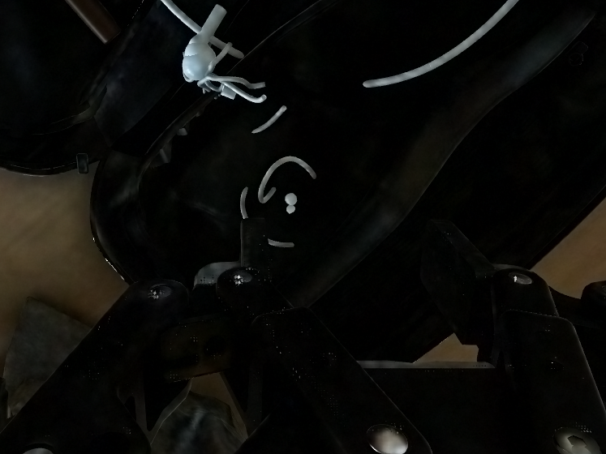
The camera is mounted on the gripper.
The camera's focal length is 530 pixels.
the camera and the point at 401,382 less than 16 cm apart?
Yes.
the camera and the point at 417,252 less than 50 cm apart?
Yes.
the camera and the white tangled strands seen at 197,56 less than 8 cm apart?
No.
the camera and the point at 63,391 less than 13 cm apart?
Yes.
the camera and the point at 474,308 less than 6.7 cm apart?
No.
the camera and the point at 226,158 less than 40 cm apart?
Yes.
